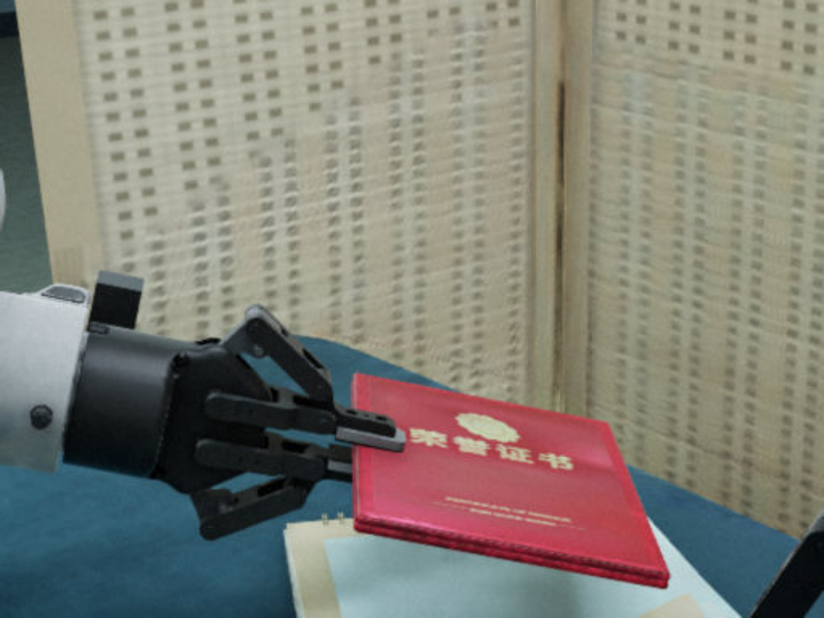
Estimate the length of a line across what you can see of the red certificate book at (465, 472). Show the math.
Actual span ≈ 15.7 cm
Edges: (352, 451), (642, 506)
Apparent span = sqrt((642 - 352)^2 + (506 - 451)^2) = 295 px
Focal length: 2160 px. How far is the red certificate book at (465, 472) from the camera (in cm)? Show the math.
Distance from the camera = focal length * actual span / apparent span = 2160 * 15.7 / 295 = 115.0 cm
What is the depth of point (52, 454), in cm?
109.4
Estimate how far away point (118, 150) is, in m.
1.655
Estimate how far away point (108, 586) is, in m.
1.252
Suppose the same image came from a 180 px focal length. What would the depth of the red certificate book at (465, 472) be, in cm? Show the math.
Distance from the camera = focal length * actual span / apparent span = 180 * 15.7 / 295 = 9.6 cm
